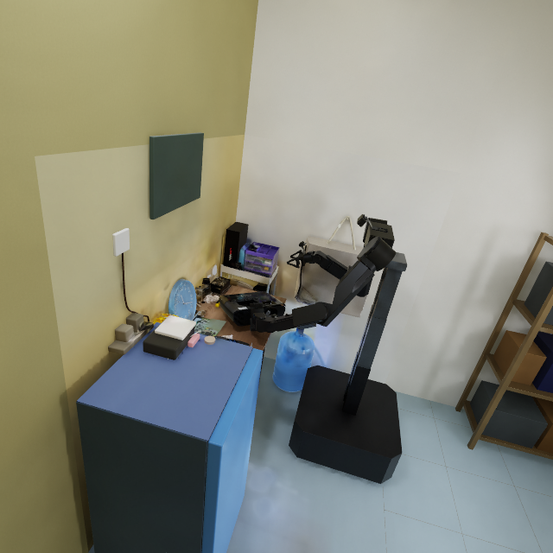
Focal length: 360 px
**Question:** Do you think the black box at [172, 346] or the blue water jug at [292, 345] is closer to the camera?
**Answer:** The black box

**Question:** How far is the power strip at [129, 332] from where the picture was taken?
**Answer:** ~4.4 feet

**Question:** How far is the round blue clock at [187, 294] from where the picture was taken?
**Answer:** ~6.0 feet

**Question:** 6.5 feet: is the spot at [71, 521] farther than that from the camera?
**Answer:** Nope

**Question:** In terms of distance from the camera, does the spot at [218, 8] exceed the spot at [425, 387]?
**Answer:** Nope

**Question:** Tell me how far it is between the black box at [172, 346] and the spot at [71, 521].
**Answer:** ~2.5 feet

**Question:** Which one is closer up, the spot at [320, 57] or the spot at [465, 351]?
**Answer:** The spot at [320, 57]

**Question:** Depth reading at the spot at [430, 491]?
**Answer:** ~6.7 feet

